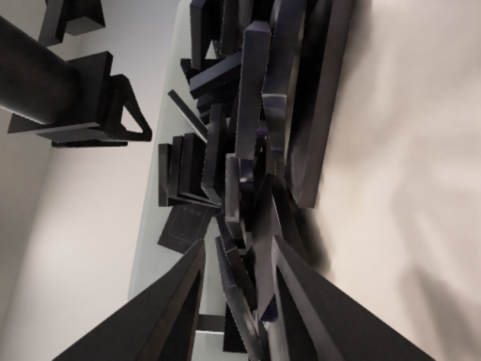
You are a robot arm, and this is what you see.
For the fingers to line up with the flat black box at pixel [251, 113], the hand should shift 10 mm right.
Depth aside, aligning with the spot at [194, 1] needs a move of 59 mm left and 165 mm up.
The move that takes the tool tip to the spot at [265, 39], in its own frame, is 17 mm right, 101 mm up and 74 mm forward.
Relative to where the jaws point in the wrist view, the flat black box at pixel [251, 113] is 54 mm up.
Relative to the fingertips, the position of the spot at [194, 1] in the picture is higher.
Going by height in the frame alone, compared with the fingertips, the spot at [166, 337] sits lower.
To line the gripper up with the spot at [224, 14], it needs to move 18 mm left.
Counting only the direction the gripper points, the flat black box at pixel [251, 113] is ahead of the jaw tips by 84 mm.
